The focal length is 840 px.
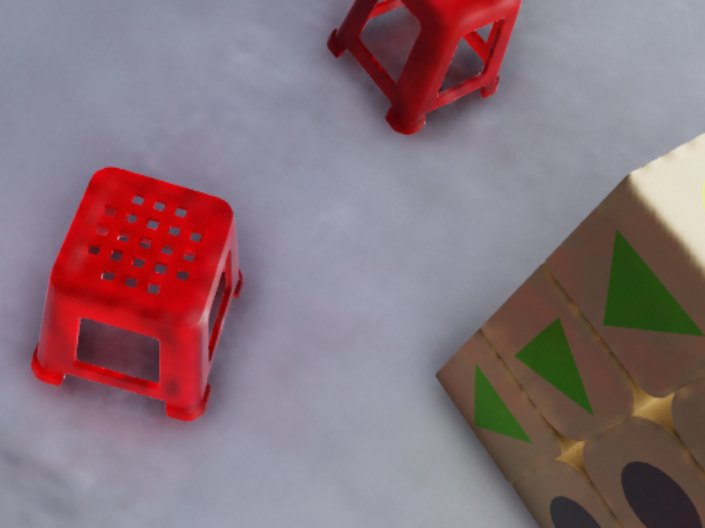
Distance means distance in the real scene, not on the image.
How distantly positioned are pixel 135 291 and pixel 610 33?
0.183 metres

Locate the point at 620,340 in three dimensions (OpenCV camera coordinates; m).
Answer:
(0.043, 0.012, 0.139)

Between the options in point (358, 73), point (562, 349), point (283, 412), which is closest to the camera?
point (562, 349)

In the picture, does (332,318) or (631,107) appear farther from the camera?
(631,107)

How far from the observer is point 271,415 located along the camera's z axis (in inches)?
7.28

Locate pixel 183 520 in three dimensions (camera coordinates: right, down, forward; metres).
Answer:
(-0.035, 0.052, 0.171)

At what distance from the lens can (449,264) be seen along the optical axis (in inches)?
8.39

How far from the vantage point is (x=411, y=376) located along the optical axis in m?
0.197

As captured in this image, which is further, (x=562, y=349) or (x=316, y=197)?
(x=316, y=197)

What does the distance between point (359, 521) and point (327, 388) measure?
1.15 inches

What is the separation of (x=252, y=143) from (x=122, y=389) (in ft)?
0.238

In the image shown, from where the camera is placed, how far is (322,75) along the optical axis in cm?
23.1

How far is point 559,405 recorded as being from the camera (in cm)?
16.1

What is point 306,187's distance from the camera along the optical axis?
21.3 cm

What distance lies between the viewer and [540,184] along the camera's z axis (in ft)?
0.759

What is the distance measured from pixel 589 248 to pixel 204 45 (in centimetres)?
13.3

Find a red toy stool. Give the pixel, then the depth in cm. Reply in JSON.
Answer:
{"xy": [84, 295], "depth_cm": 14.7}

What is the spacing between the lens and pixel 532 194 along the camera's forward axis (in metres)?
0.229
